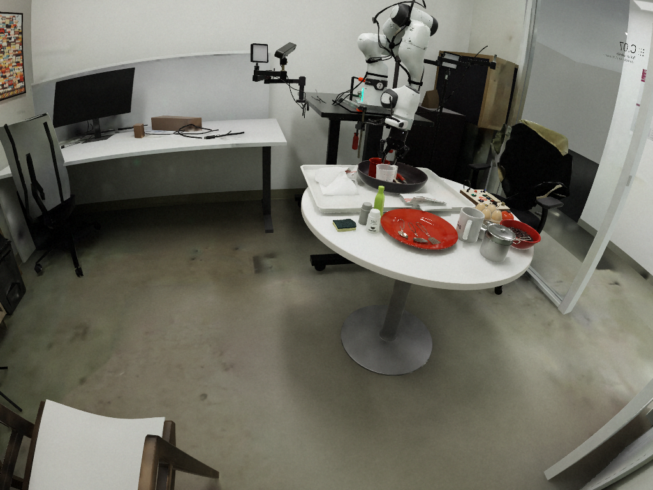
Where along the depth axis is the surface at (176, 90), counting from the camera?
It's 2108 mm away.

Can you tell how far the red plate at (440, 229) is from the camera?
Somewhere near 1031 mm.

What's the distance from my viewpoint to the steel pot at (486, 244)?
893 mm or so.

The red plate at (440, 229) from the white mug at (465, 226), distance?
Estimated: 91 mm.

